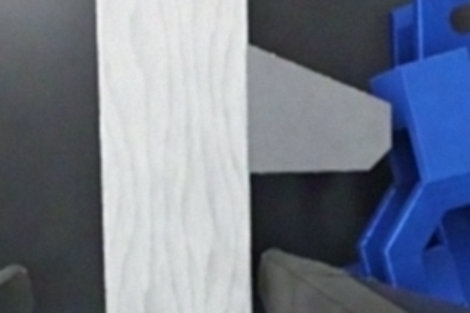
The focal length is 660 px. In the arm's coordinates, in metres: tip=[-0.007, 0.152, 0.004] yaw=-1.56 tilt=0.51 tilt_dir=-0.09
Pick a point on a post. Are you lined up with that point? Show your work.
Post: pixel (160, 92)
Where the gripper would land: (139, 253)
Gap right in the picture ~ 0.005 m
Gap up in the picture ~ 0.040 m
Picture right, in the arm's axes = (cos(yaw), sin(yaw)) = (cos(-1.56), sin(-1.56)) = (0.011, -1.000)
Picture up, in the arm's axes = (-sin(yaw), cos(yaw)) = (1.000, 0.011)
Move = gap right * picture right + gap up * picture up = 0.005 * (0.011, -1.000) + 0.040 * (1.000, 0.011) = (0.040, -0.005) m
Goal = tip + move = (-0.007, 0.152) + (0.040, -0.005) = (0.033, 0.147) m
Distance to move = sqrt(0.040**2 + (-0.005)**2) = 0.040 m
Lined up (within 0.02 m)? 0.040 >= 0.02, so no
